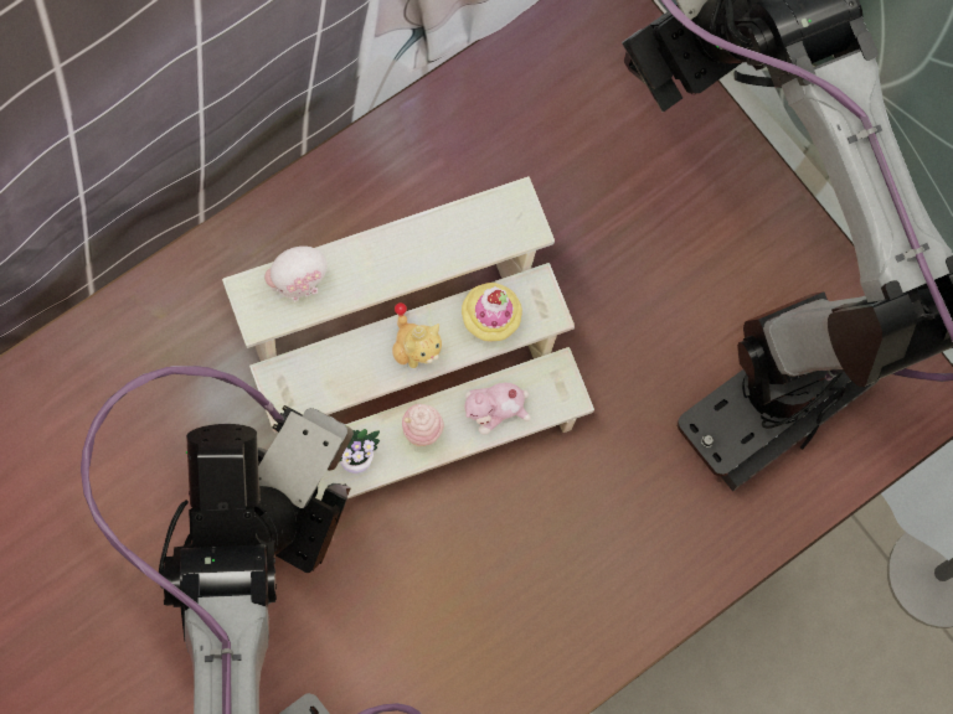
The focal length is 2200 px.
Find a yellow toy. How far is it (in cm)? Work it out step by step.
Pixel: (489, 314)
Edges: (461, 312), (522, 312)
Apparent size = 522 - 461 = 61 px
True size ≈ 5.5 cm
Distance from the camera = focal length × true size / apparent size = 2200 × 5.5 / 61 = 198.4 cm
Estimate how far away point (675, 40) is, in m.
1.791
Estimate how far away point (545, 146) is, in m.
2.182
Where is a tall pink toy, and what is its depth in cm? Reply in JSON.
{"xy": [425, 422], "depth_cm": 197.8}
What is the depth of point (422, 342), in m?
1.949
